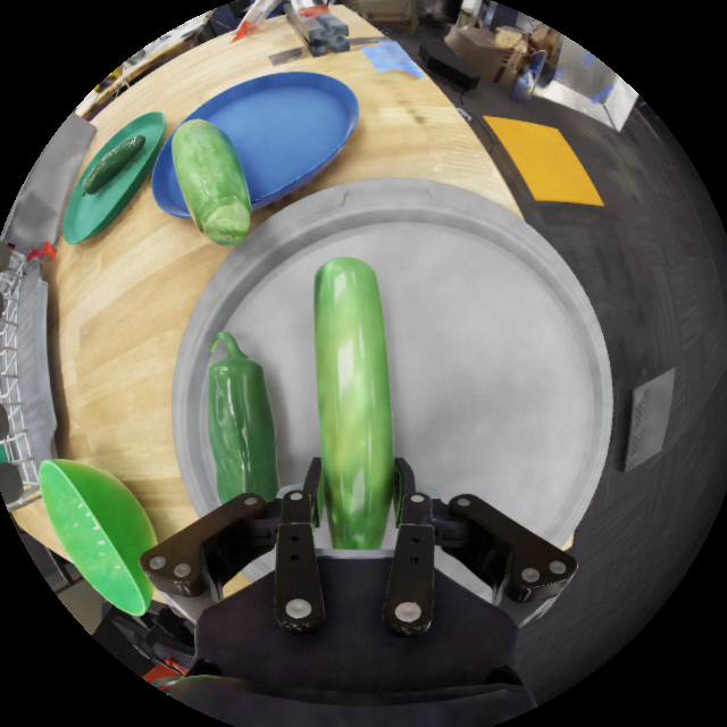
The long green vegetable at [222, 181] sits 0.099 m from the camera.
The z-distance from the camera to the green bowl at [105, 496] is 0.111 m.
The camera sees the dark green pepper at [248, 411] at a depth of 0.123 m.
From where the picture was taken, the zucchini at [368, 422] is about 0.117 m away.
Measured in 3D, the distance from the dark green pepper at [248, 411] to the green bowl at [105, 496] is 0.154 m.
